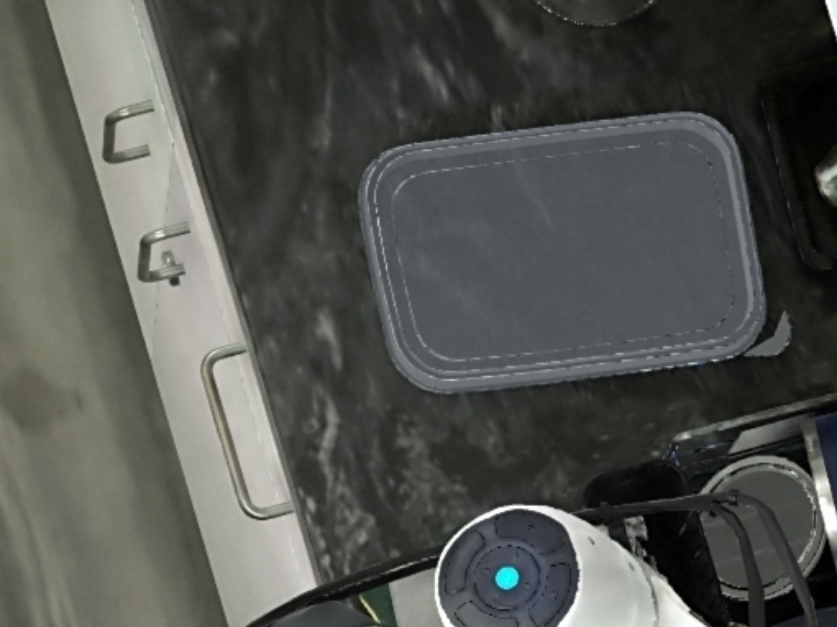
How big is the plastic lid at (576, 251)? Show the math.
Actual size ≈ 22.7 cm
Edges: (371, 277), (754, 229)
Size in pixels = √((754 - 371)² + (277 - 229)²) = 386 px
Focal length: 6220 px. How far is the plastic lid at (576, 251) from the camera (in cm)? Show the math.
Depth = focal length × actual size / size in pixels = 6220 × 22.7 / 386 = 365.8 cm
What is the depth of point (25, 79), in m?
4.525
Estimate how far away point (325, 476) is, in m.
3.601
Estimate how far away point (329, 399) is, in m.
3.610
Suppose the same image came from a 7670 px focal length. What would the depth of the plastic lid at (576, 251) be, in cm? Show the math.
Depth = focal length × actual size / size in pixels = 7670 × 22.7 / 386 = 451.1 cm
